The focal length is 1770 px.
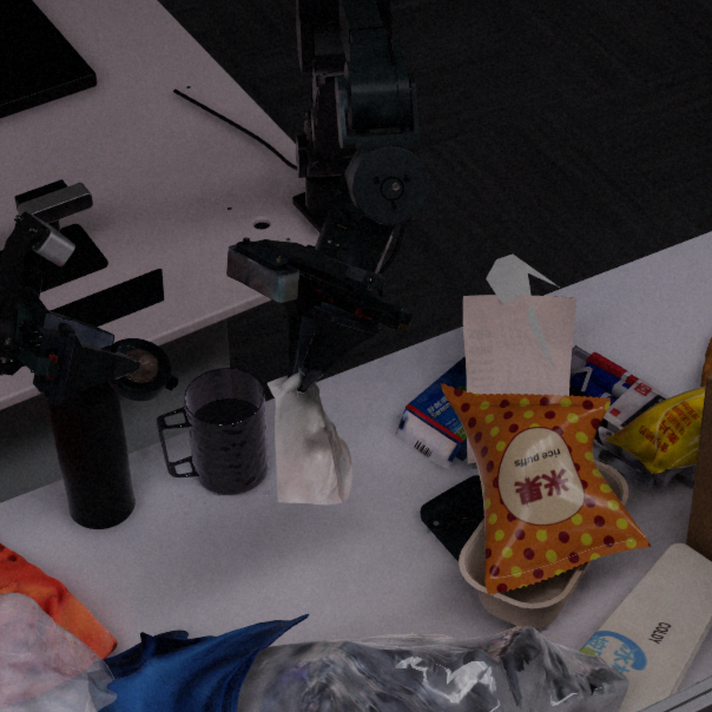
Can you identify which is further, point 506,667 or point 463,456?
point 463,456

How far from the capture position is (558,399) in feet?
5.204

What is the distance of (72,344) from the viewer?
1344 mm

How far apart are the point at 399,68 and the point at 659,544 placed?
0.540 metres

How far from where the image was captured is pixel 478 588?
1.560 meters

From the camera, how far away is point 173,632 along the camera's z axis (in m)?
1.599

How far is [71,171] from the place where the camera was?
209.8cm

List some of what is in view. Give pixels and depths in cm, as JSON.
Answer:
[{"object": "flat sheet", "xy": [532, 330], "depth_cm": 177.3}, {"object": "clear dark cup", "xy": [226, 428], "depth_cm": 166.5}, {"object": "tissue", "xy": [298, 465], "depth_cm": 149.0}]

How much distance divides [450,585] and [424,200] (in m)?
0.425

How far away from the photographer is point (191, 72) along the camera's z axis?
2.242 meters

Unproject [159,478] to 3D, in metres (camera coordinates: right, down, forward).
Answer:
(-0.193, 0.120, 1.752)

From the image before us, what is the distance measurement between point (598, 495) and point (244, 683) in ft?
1.217

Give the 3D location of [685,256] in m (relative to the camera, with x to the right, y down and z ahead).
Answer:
(0.369, -0.112, 1.977)

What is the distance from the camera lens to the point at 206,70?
2.245m

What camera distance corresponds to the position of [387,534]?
5.550 feet

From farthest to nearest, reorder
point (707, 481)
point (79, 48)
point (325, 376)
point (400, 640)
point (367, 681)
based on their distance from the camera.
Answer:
point (325, 376) > point (79, 48) > point (707, 481) > point (400, 640) > point (367, 681)

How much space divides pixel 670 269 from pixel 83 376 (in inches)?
32.26

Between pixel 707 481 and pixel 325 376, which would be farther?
pixel 325 376
